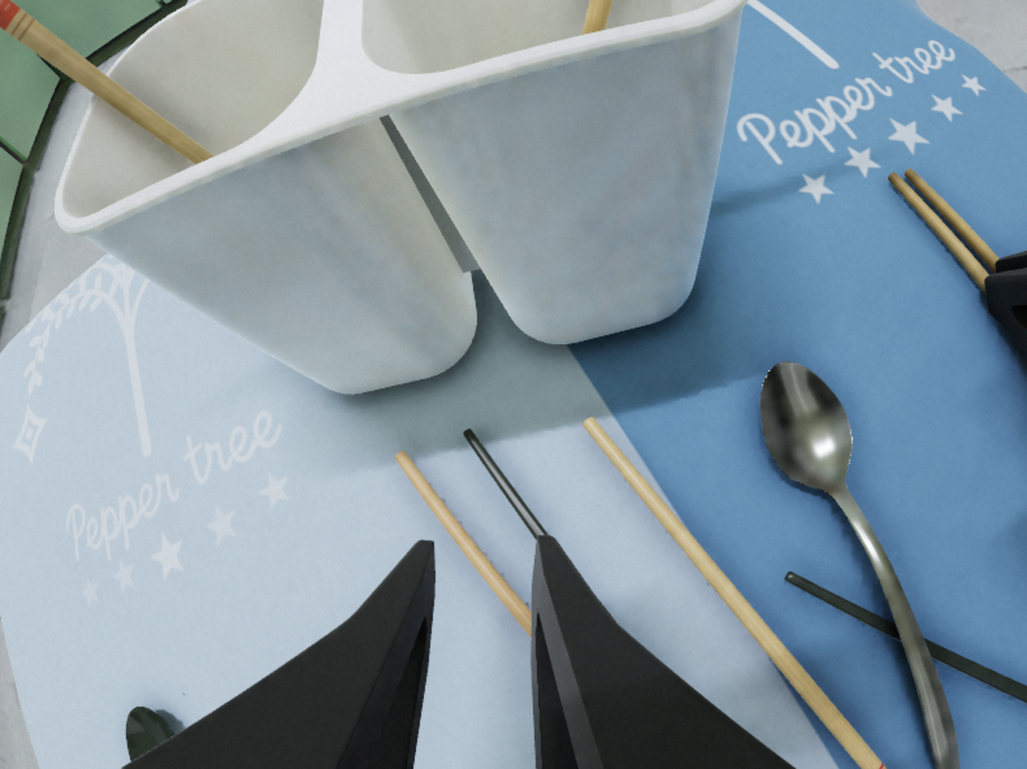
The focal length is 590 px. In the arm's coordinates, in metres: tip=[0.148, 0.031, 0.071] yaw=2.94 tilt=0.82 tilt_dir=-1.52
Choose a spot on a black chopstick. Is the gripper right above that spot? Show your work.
Black chopstick: pixel (536, 528)
Where the gripper would land: (542, 563)
Error right in the image ~ -0.001 m
Error up in the image ~ 0.011 m
Image right, in the arm's axes = (cos(yaw), sin(yaw)) = (cos(2.94), sin(2.94)) = (-0.980, 0.200)
Image up, in the arm's axes = (-sin(yaw), cos(yaw)) = (-0.200, -0.980)
Move = error right * image right + error up * image up = -0.001 * (-0.980, 0.200) + 0.011 * (-0.200, -0.980) = (-0.001, -0.011) m
Goal = tip + move = (0.148, 0.031) + (-0.001, -0.011) = (0.147, 0.020) m
Length of the move = sqrt((-0.001)**2 + (-0.011)**2) = 0.011 m
Lined up (within 0.02 m)? 0.011 < 0.02, so yes
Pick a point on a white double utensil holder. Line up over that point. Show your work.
White double utensil holder: pixel (583, 207)
Where the gripper would land: (542, 563)
Error right in the image ~ 0.020 m
Error up in the image ~ 0.071 m
Image right, in the arm's axes = (cos(yaw), sin(yaw)) = (cos(2.94), sin(2.94)) = (-0.980, 0.200)
Image up, in the arm's axes = (-sin(yaw), cos(yaw)) = (-0.200, -0.980)
Move = error right * image right + error up * image up = 0.020 * (-0.980, 0.200) + 0.071 * (-0.200, -0.980) = (-0.034, -0.066) m
Goal = tip + move = (0.148, 0.031) + (-0.034, -0.066) = (0.114, -0.035) m
Length of the move = sqrt((-0.034)**2 + (-0.066)**2) = 0.074 m
Lined up already (within 0.02 m)? 0.074 >= 0.02, so no
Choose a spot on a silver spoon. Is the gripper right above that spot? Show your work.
Silver spoon: pixel (813, 434)
Where the gripper would land: (542, 563)
Error right in the image ~ 0.083 m
Error up in the image ~ 0.036 m
Image right, in the arm's axes = (cos(yaw), sin(yaw)) = (cos(2.94), sin(2.94)) = (-0.980, 0.200)
Image up, in the arm's axes = (-sin(yaw), cos(yaw)) = (-0.200, -0.980)
Move = error right * image right + error up * image up = 0.083 * (-0.980, 0.200) + 0.036 * (-0.200, -0.980) = (-0.089, -0.019) m
Goal = tip + move = (0.148, 0.031) + (-0.089, -0.019) = (0.059, 0.012) m
Length of the move = sqrt((-0.089)**2 + (-0.019)**2) = 0.091 m
Lined up (within 0.02 m)? 0.091 >= 0.02, so no
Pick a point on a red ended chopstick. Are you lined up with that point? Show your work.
Red ended chopstick: pixel (66, 60)
Where the gripper would land: (542, 563)
Error right in the image ~ -0.096 m
Error up in the image ~ 0.095 m
Image right, in the arm's axes = (cos(yaw), sin(yaw)) = (cos(2.94), sin(2.94)) = (-0.980, 0.200)
Image up, in the arm's axes = (-sin(yaw), cos(yaw)) = (-0.200, -0.980)
Move = error right * image right + error up * image up = -0.096 * (-0.980, 0.200) + 0.095 * (-0.200, -0.980) = (0.075, -0.112) m
Goal = tip + move = (0.148, 0.031) + (0.075, -0.112) = (0.223, -0.081) m
Length of the move = sqrt(0.075**2 + (-0.112)**2) = 0.135 m
Lined up (within 0.02 m)? 0.135 >= 0.02, so no
